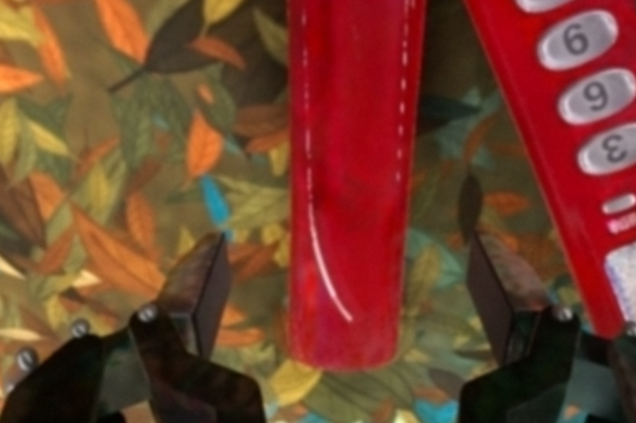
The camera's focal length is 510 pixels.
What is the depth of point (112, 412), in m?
0.112
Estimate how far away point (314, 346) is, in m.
0.221
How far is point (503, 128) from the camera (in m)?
0.212
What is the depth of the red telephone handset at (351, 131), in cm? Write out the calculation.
Actual span ≈ 4.2 cm
Edge pixels: (290, 131), (414, 131)
Span in the image = 414 - 290 = 124 px
Distance from the camera = focal length * actual span / span in the image = 510 * 4.2 / 124 = 17.3 cm
